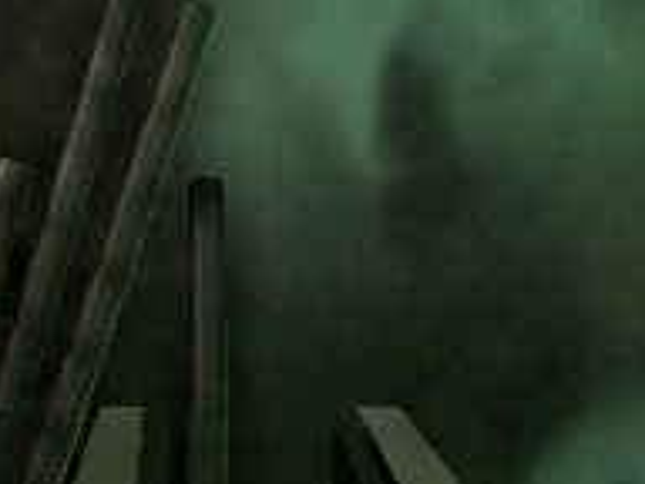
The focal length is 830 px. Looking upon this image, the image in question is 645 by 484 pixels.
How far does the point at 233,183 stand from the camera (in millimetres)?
140

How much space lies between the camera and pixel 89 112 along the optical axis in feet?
0.427

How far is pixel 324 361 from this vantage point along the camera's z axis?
0.461ft

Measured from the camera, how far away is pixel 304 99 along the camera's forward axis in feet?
0.465

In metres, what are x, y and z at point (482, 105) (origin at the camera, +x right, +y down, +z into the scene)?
(0.025, -0.024, 0.146)

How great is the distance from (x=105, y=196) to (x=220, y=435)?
0.139ft

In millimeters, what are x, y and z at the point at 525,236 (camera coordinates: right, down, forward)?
(31, -2, 146)

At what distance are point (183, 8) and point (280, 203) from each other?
0.120 ft

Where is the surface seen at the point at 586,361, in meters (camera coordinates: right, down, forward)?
(0.040, 0.018, 0.147)

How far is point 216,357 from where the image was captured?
0.132m

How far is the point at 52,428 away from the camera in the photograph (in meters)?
0.128

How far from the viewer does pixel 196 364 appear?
13.1cm

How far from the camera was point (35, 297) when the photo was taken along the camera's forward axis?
12.8 centimetres

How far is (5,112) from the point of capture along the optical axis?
0.442 feet
